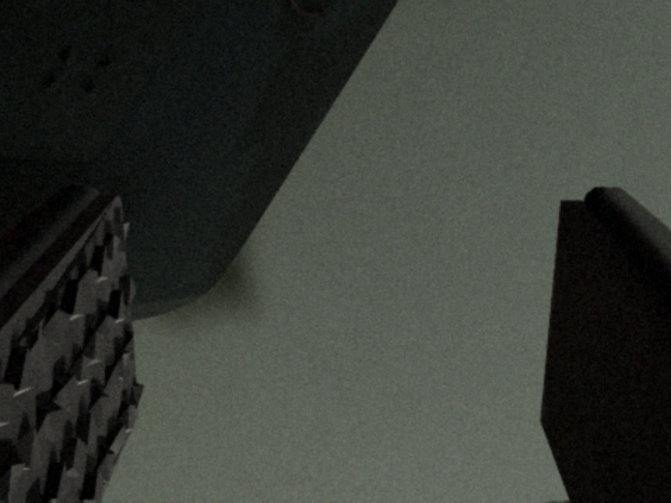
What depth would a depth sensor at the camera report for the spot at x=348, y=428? 1026 millimetres.
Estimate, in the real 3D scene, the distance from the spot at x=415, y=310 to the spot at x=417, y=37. 299 millimetres.
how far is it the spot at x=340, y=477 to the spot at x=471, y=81 469 millimetres.
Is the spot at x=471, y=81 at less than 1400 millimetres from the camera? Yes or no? Yes.
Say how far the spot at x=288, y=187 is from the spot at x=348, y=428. 284 millimetres.
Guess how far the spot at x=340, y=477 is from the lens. 1033 millimetres.
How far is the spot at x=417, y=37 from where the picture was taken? 970 millimetres.
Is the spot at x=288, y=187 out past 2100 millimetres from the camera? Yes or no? No.
